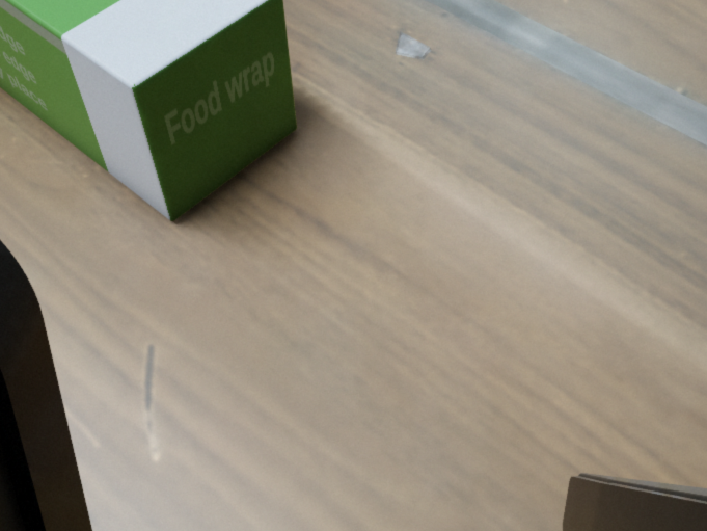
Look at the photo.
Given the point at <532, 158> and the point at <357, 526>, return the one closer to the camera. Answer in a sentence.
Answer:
Of the point at <532, 158> and the point at <357, 526>, the lower depth value goes to the point at <357, 526>.
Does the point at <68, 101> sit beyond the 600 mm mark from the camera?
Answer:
No
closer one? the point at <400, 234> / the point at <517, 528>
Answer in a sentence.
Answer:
When the point at <400, 234> and the point at <517, 528> are compared by distance to the camera, the closer is the point at <517, 528>.
